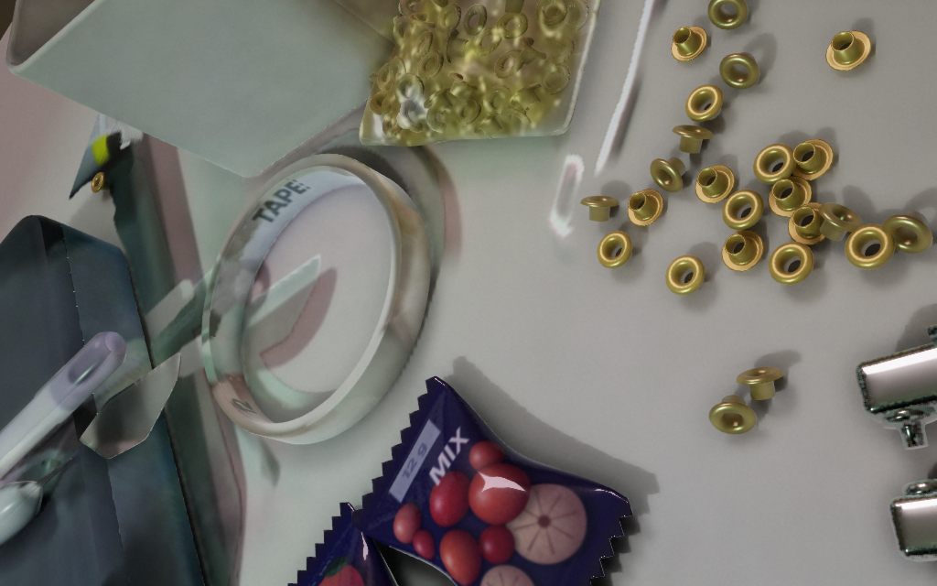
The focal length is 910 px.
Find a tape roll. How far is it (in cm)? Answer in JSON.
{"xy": [264, 211], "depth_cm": 28.0}
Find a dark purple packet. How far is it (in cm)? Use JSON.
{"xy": [487, 517], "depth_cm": 19.2}
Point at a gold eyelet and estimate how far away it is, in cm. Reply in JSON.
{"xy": [660, 168], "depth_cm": 20.0}
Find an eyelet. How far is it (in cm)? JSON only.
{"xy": [721, 15], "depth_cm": 20.5}
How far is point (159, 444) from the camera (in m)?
0.284
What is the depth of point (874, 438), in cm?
16.3
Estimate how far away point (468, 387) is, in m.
0.223
